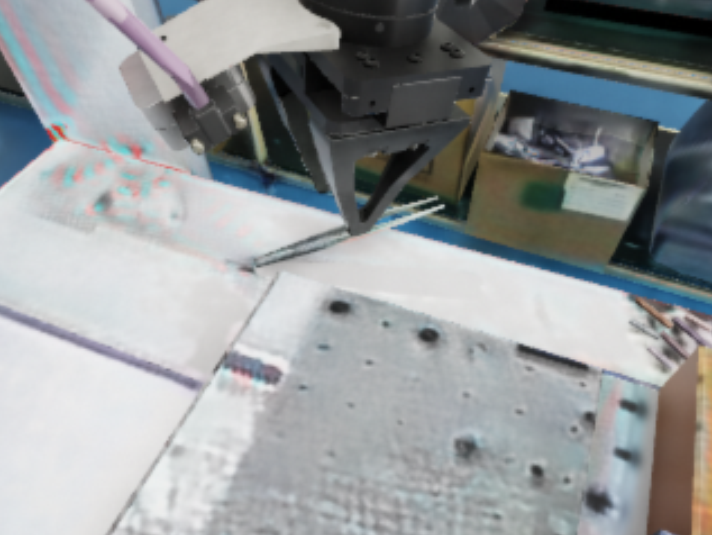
the cardboard box @ [571, 225] real width	281 mm.
the cardboard box @ [571, 225] depth (from camera)	991 mm.
